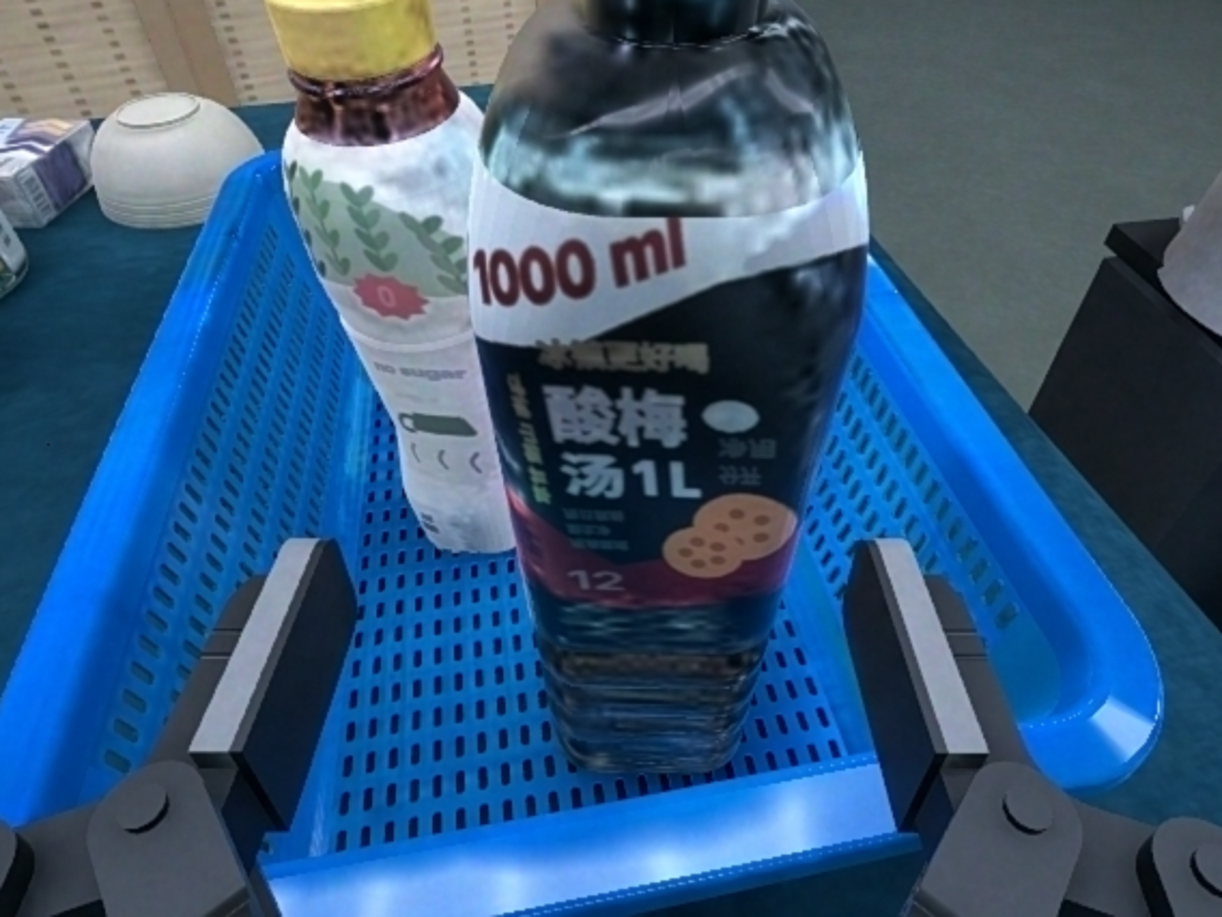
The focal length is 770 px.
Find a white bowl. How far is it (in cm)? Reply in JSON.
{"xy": [166, 177], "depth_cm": 51.1}
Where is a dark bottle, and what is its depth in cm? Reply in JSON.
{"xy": [736, 207], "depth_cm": 10.4}
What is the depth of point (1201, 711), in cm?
28.0
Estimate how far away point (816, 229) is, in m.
0.109
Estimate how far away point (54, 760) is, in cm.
16.7
